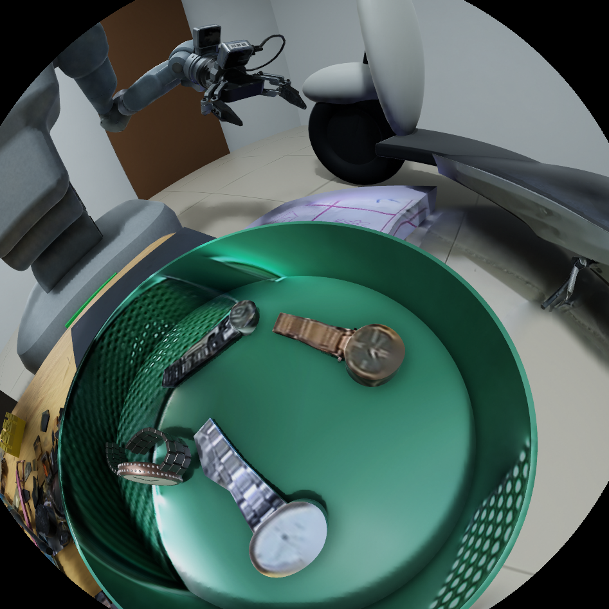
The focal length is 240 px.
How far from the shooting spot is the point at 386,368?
12.5 cm

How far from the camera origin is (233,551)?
3.02 inches

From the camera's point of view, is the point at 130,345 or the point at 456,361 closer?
the point at 456,361

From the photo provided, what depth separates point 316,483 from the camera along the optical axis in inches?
3.96

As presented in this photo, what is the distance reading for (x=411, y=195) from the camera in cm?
59.6

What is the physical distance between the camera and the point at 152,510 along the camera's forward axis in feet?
0.30

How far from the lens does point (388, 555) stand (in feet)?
0.22

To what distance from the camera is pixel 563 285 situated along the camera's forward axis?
0.34 meters

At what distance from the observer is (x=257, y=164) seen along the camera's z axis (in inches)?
55.45

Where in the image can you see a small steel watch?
(236,326)

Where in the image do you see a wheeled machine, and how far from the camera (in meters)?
(346, 114), 0.687 meters

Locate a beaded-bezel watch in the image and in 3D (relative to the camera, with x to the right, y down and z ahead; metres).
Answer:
(177,462), at (-0.065, 0.081, 0.094)

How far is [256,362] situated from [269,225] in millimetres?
97

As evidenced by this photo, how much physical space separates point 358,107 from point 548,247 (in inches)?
31.75

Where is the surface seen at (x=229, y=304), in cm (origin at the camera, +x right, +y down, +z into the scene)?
(-6.3, 0.0, 19.7)

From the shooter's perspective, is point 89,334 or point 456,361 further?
point 89,334

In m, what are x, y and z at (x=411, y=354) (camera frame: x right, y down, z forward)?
(0.067, 0.031, 0.140)

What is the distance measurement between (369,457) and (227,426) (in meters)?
0.08

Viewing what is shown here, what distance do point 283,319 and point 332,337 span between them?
40mm

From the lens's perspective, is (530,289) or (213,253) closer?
(213,253)

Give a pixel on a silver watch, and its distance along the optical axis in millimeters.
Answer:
[301, 536], 72 millimeters
